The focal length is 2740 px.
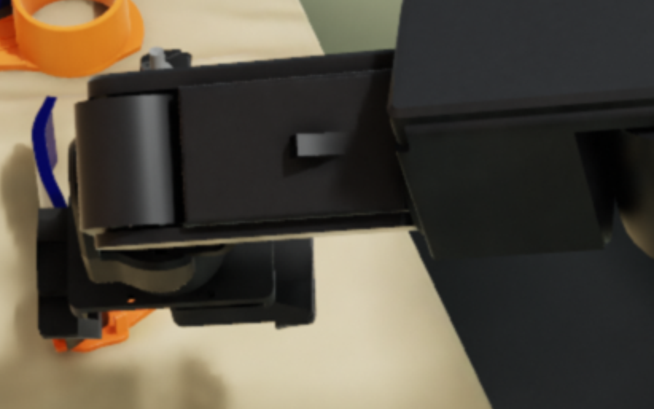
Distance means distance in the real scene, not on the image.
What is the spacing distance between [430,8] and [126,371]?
1.440 ft

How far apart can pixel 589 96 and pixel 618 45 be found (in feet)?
0.092

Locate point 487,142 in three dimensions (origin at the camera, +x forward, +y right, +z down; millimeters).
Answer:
(1129, 66, -25)

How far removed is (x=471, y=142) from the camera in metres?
1.130

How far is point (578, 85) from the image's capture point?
111.2 cm

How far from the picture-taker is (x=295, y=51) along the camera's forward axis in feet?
5.558

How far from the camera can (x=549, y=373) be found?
217.1cm

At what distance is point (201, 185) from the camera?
1.195m

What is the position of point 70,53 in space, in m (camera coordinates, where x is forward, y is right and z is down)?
(1.668, -0.156, -0.092)

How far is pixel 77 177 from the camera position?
4.173 feet

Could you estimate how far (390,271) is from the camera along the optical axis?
1578 mm

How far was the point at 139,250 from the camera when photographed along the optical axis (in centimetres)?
130.8

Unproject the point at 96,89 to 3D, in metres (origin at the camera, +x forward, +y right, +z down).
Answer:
(1.221, -0.103, -0.051)

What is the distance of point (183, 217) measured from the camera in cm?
121.2
